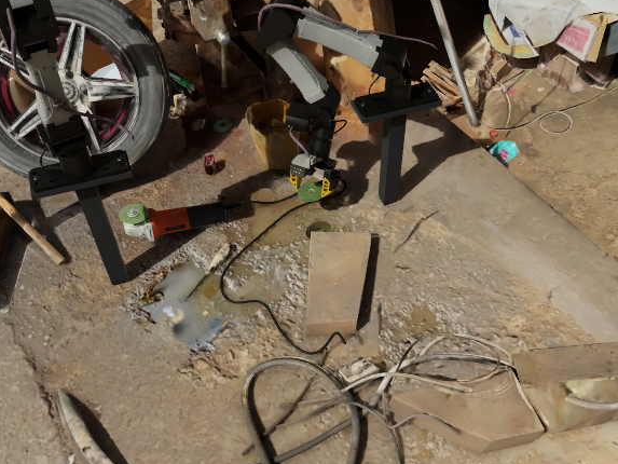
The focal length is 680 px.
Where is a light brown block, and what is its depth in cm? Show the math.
Position in the image: (329, 264)
Edges: (308, 283), (363, 286)
Size in the image = √((363 − 308)² + (286 − 283)²) = 55 px
True size ≈ 13.5 cm
Depth = focal length × true size ÷ size in the image = 680 × 13.5 ÷ 55 = 166.9 cm
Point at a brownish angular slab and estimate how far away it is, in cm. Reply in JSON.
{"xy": [605, 370], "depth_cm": 142.1}
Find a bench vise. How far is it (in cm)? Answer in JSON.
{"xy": [186, 26], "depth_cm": 174.6}
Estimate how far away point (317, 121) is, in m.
1.694
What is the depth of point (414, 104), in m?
1.644
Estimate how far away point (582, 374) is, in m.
1.415
